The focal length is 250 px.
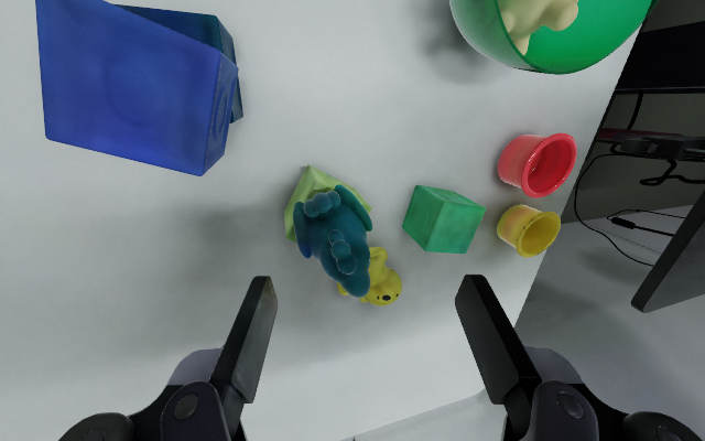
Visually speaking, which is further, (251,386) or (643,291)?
(643,291)

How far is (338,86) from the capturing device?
0.690ft

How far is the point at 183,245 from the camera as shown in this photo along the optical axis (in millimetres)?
233

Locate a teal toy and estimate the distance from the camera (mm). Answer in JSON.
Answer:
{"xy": [346, 249], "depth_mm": 137}

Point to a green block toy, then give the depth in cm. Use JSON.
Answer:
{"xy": [458, 221], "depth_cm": 24.1}

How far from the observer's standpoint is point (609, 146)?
1189mm

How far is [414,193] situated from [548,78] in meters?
0.184

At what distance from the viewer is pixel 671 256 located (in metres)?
0.290

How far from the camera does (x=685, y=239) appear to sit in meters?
0.278

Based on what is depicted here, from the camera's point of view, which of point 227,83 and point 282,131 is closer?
point 227,83

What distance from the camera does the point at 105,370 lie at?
0.878ft

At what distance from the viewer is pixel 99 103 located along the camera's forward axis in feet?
0.310

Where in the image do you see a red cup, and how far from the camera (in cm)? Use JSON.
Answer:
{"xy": [548, 163], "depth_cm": 28.7}

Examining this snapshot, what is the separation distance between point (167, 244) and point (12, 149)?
113 millimetres

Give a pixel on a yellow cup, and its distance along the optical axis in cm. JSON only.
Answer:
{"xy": [537, 233], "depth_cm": 33.2}

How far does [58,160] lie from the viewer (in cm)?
18.1

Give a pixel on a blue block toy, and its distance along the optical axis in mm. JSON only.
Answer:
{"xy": [140, 101], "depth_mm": 97}

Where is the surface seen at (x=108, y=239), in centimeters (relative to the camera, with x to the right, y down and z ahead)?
(-21.2, 1.7, 21.3)

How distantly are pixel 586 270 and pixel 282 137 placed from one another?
4.168 feet

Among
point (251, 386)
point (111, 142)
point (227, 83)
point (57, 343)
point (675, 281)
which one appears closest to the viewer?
point (251, 386)

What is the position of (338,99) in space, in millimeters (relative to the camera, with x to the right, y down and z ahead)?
(-12, -105, 215)

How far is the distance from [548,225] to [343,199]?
0.296 m
